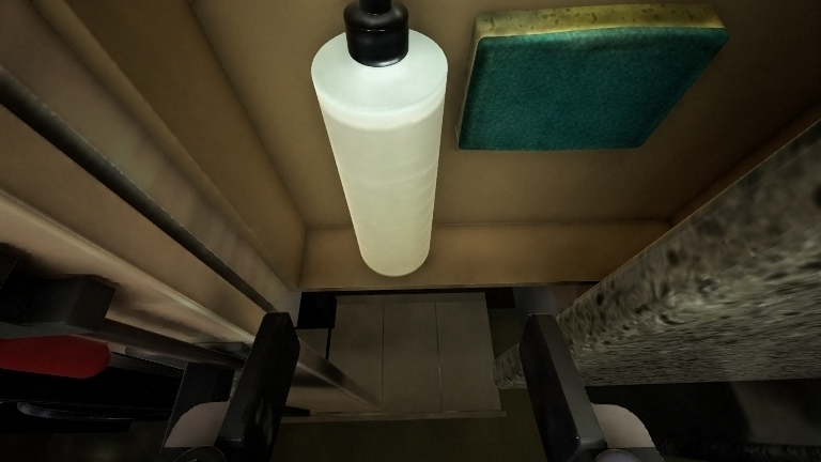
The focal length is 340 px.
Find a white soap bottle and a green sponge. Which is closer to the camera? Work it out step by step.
White soap bottle: at (390, 145), depth ≈ 15.6 cm
Green sponge: at (507, 87), depth ≈ 17.8 cm
Comparison: 15.6 < 17.8
Answer: white soap bottle
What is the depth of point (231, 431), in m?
0.08
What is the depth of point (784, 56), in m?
0.19
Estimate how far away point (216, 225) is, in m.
0.19
